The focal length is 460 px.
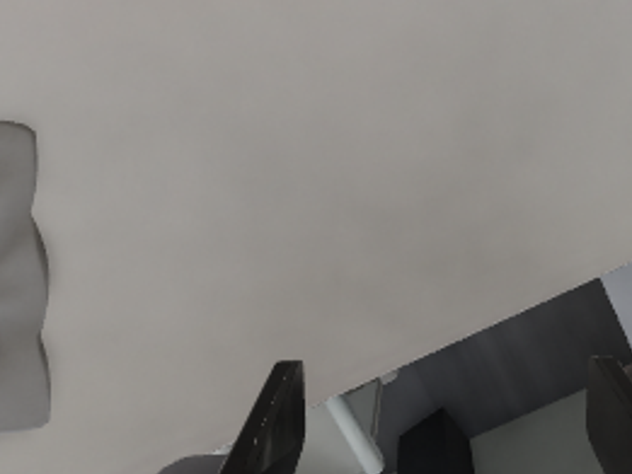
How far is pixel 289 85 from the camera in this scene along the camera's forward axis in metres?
0.18

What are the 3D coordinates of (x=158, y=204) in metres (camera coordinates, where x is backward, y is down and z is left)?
(-0.210, -0.018, 0.059)

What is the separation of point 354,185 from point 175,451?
141mm

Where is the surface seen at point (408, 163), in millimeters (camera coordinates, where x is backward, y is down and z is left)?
(-181, -32, -40)

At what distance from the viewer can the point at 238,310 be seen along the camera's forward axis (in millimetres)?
217

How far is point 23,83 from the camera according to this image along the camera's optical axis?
0.678 ft

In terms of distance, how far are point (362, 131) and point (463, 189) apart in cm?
4.8

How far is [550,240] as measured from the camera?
17.7 centimetres

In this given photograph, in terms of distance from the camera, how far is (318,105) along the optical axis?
182 mm

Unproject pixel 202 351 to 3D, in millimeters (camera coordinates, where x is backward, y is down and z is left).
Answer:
(-226, 42, 41)

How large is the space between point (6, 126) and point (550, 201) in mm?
221

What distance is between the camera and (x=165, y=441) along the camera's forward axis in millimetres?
243

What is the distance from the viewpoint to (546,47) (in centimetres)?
15.3

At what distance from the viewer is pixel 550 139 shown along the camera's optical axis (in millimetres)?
164

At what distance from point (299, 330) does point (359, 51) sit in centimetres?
11.8

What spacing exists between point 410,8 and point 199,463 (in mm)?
152

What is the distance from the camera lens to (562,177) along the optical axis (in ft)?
0.55
